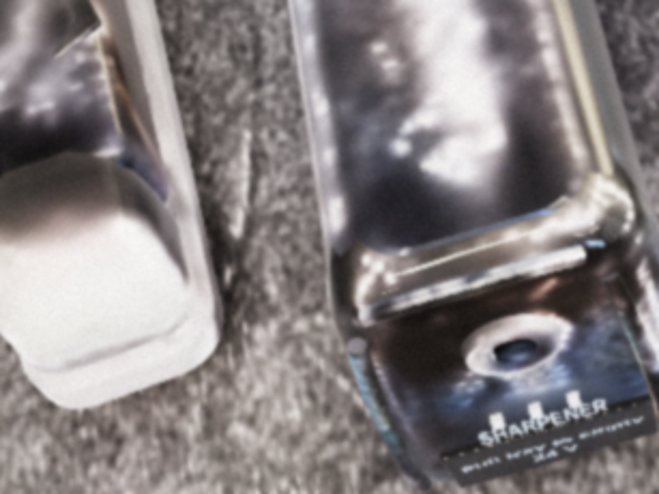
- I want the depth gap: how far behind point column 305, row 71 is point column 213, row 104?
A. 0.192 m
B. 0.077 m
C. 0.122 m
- C
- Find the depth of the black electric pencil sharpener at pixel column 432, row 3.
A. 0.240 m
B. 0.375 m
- B
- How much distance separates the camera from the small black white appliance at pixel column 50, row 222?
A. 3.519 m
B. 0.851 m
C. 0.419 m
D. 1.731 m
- C
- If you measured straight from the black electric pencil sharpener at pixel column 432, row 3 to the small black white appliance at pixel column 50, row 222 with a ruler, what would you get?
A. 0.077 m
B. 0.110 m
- B
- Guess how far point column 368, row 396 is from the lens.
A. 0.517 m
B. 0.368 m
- B
